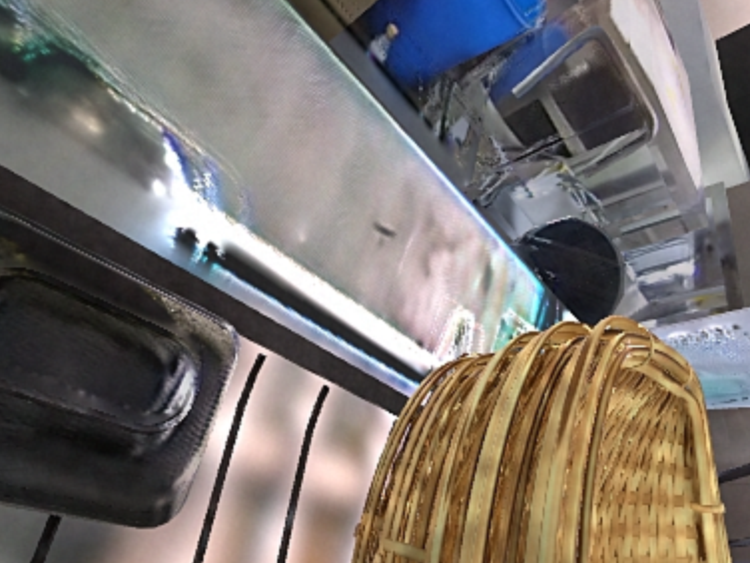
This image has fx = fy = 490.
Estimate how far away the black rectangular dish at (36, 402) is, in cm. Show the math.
True size ~ 6.6 cm
Edge pixels: (30, 506), (80, 245)
Size in pixels = sqrt((80 - 30)**2 + (506 - 245)**2) = 266 px
Distance = focal length * true size / size in pixels = 490 * 6.6 / 266 = 12.2 cm
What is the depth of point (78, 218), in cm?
17.5
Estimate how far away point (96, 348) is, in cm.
12.2
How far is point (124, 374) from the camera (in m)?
0.126
